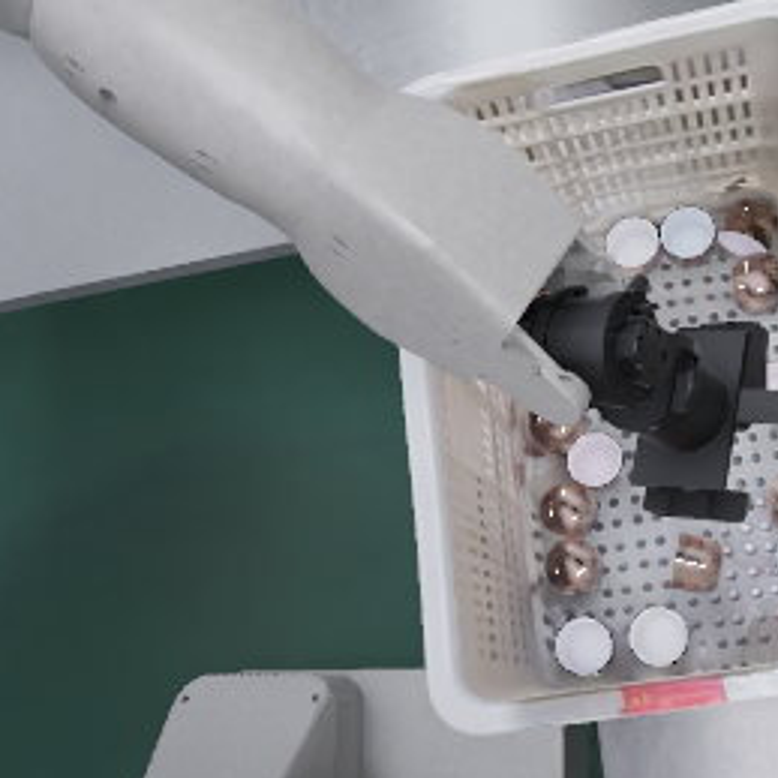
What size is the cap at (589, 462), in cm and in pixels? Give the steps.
True span ≈ 5.7 cm
Opposite edges: (567, 462), (624, 462)
Apparent span = 624 − 567 = 57 px
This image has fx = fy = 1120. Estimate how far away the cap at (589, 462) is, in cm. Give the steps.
Distance = focal length × true span ÷ apparent span = 1120 × 5.7 ÷ 57 = 112.0 cm
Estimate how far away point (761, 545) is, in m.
1.080
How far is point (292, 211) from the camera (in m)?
0.566
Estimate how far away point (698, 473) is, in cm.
69.3
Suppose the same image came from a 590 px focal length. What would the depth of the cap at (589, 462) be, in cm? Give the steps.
Distance = focal length × true span ÷ apparent span = 590 × 5.7 ÷ 57 = 59.0 cm
